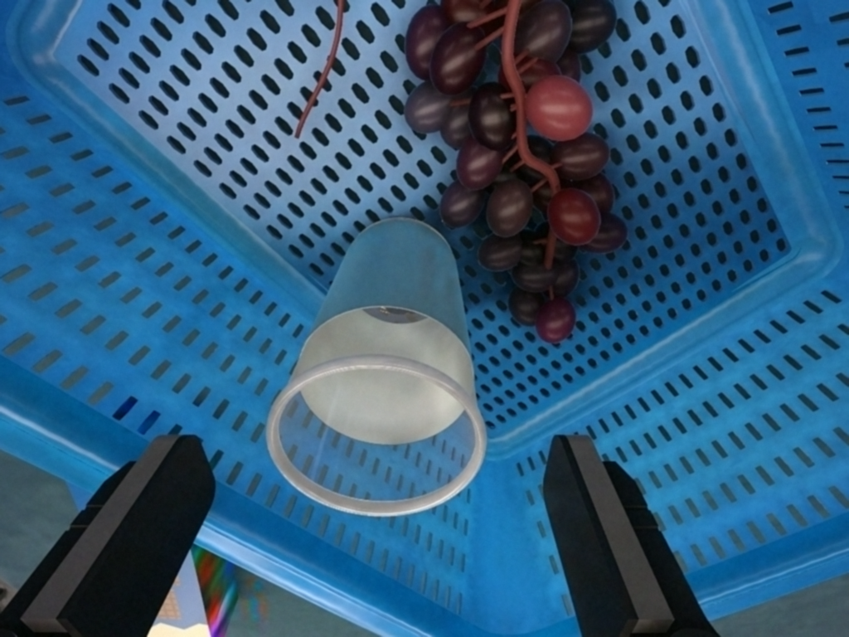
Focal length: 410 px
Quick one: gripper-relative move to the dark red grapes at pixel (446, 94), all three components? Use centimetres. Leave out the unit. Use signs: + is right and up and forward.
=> [1.8, 7.1, 8.4]
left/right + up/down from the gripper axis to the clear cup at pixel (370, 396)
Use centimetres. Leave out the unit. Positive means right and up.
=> [-0.9, -2.3]
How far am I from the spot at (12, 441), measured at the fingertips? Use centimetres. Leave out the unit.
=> 9.8
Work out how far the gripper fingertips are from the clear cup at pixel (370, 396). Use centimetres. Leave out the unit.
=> 5.1
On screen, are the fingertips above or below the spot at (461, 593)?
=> above
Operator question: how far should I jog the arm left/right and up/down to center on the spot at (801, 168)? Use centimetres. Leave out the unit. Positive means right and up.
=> [16.0, 4.4]
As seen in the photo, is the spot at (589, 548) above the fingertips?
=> no
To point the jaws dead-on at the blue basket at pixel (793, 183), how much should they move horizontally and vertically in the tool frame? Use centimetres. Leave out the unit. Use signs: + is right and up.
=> [16.2, 3.8]
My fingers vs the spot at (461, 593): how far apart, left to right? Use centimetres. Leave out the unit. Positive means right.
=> 2.7
